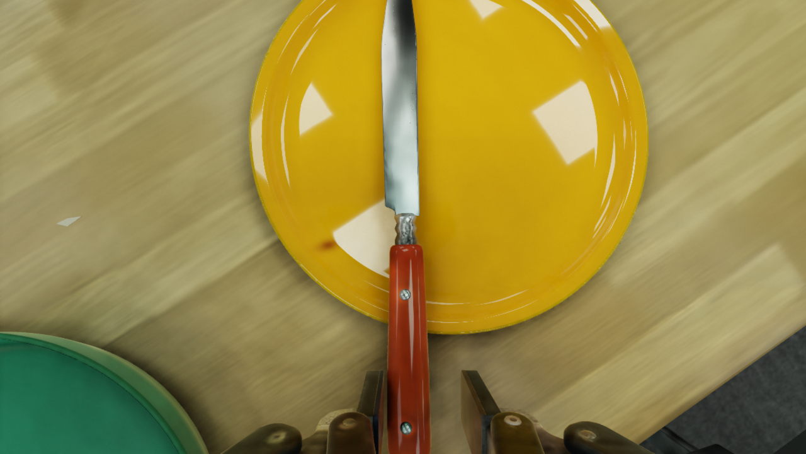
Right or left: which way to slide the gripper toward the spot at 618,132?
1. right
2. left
1
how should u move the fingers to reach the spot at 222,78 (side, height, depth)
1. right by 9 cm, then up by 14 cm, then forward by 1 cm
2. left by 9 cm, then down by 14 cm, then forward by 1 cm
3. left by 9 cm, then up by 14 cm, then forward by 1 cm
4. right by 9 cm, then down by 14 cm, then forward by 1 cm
3
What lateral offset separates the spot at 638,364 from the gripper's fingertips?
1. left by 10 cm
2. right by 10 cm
2
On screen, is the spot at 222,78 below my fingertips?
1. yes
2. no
2
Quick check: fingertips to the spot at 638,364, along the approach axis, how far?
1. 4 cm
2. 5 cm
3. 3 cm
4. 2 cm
4
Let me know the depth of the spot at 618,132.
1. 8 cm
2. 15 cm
2
